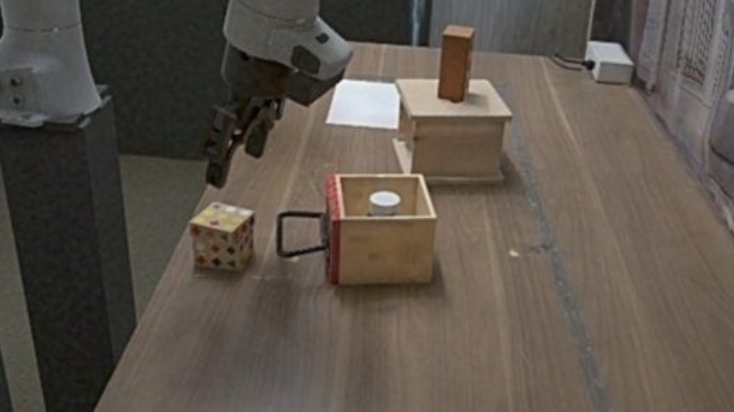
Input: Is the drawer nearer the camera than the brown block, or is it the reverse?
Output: The drawer is the nearer one.
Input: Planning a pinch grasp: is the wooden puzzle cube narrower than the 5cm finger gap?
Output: no
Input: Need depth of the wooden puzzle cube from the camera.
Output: I'd estimate 95.3cm.
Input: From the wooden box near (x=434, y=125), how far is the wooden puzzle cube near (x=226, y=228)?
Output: It comes to 36.0cm.
